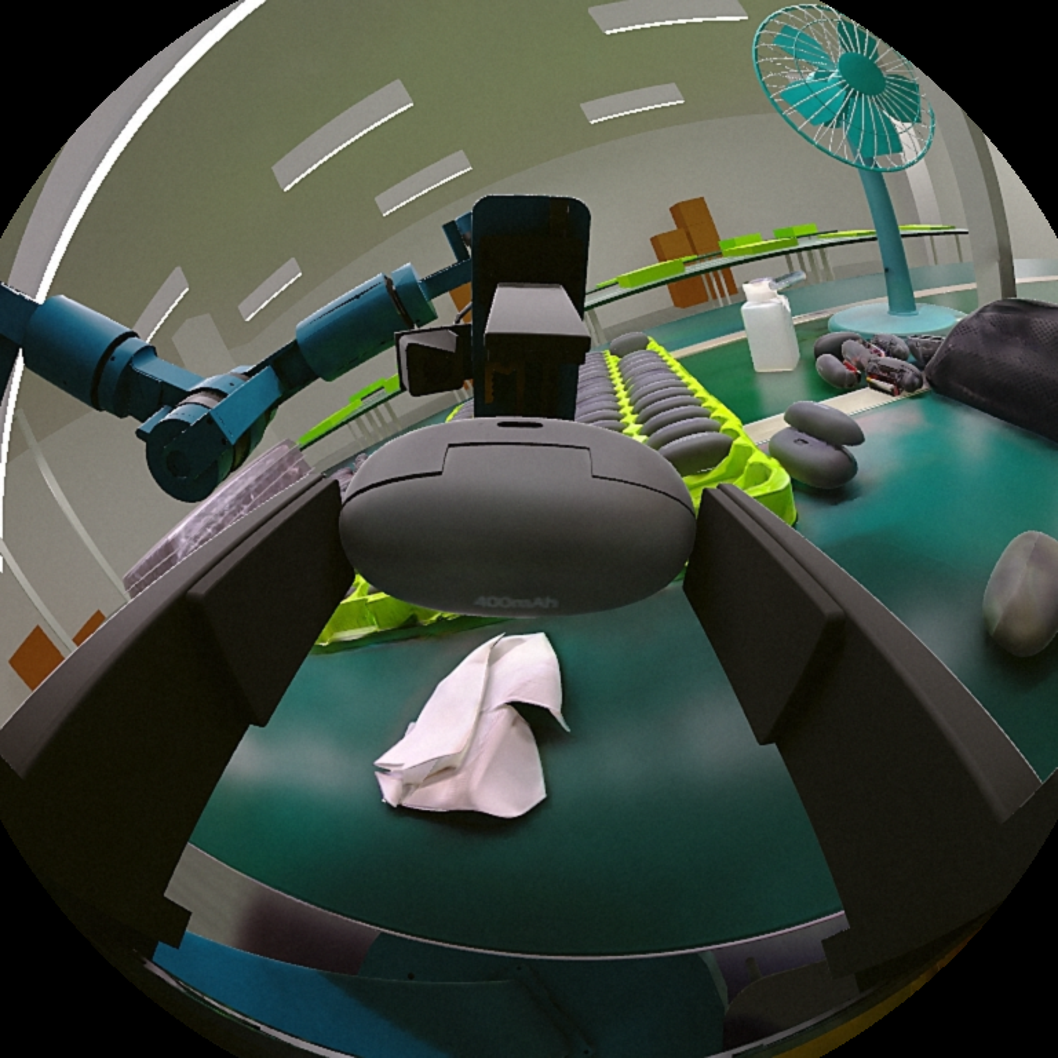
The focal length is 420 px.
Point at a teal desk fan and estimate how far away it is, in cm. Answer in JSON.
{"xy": [923, 320], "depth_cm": 30.8}
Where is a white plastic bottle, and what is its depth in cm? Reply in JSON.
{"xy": [770, 324], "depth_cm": 36.2}
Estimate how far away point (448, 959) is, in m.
0.367
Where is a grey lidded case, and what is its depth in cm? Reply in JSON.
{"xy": [481, 555], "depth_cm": 6.2}
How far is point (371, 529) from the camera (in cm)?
6.5
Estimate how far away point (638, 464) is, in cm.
7.3
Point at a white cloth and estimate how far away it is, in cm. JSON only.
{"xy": [459, 722], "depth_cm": 17.5}
